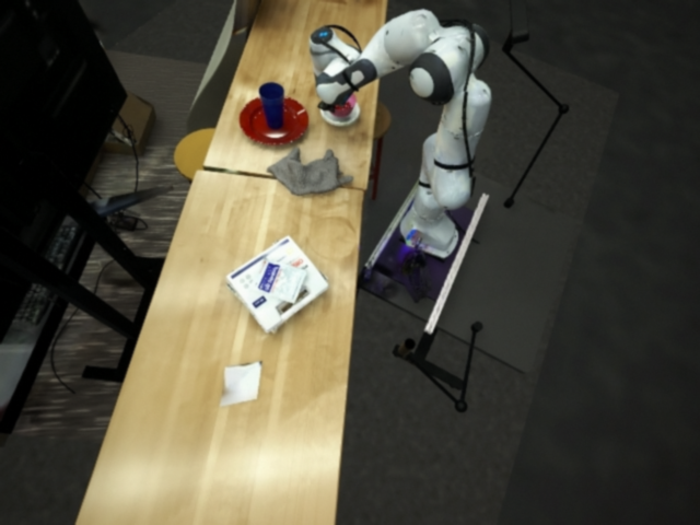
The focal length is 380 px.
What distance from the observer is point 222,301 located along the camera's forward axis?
1154 millimetres

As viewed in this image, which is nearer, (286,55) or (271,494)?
(271,494)

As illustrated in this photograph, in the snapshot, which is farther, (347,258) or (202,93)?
(202,93)

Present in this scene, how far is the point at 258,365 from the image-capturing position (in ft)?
3.540

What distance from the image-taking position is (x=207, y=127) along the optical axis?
2.421 meters

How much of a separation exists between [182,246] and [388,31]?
857mm

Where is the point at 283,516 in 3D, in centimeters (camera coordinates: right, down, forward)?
(-16.0, 61.5, 93.1)

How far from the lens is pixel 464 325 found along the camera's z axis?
1346mm

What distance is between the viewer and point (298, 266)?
1146 millimetres

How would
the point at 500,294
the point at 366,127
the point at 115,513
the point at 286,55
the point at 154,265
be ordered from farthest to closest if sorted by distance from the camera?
the point at 154,265 → the point at 286,55 → the point at 366,127 → the point at 500,294 → the point at 115,513

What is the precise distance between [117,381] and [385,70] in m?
1.760

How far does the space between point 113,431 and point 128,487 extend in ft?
0.460

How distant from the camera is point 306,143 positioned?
1.455 metres

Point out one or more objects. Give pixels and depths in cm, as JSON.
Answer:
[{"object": "grey cloth", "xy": [305, 176], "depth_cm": 134.2}, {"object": "white paper", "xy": [246, 380], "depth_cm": 105.9}, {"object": "red plate", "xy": [251, 127], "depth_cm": 144.8}, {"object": "blue cup", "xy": [275, 119], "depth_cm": 141.5}]

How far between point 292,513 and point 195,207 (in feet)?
3.111

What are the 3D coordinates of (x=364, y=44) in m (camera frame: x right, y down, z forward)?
(0.067, -0.989, 1.745)

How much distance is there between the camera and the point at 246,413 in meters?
1.024

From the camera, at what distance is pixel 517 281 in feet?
4.736
